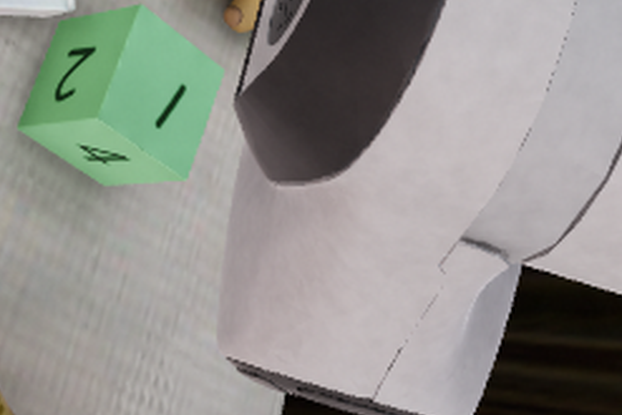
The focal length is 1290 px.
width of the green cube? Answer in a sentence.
In reality, the green cube is 91 mm wide.

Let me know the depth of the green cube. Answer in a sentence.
The range from the camera to the green cube is 629 mm.

